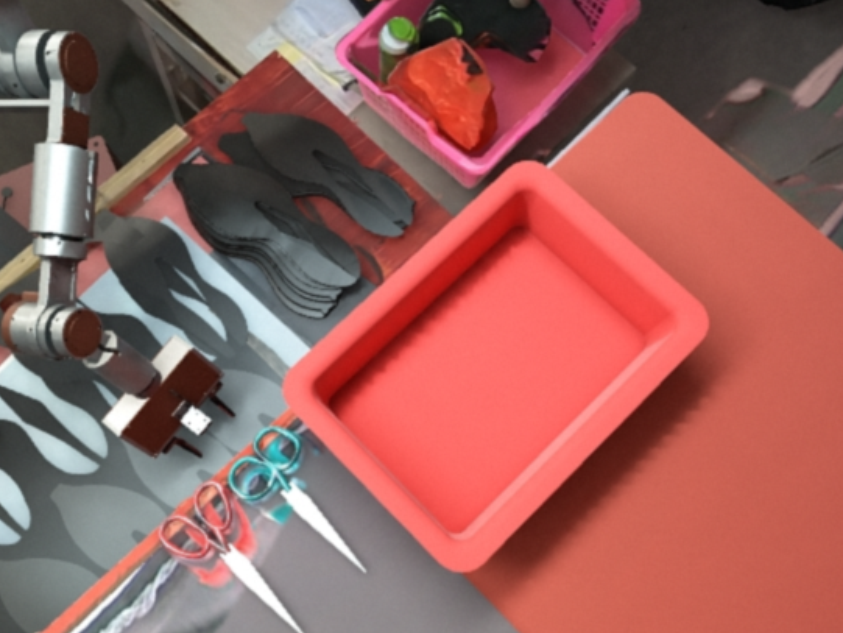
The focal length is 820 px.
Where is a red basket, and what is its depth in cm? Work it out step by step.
Position in the image: (500, 345)
Endpoints: (366, 486), (619, 232)
Size in pixels = sqrt((619 - 366)^2 + (486 - 232)^2) = 359 px
True size ≈ 36.5 cm
Distance from the camera = focal length * true size / size in pixels = 820 * 36.5 / 359 = 83.4 cm
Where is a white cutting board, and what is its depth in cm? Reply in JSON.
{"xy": [21, 382], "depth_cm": 127.6}
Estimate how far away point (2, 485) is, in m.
1.240
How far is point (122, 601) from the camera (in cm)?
85.7
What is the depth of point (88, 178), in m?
0.981
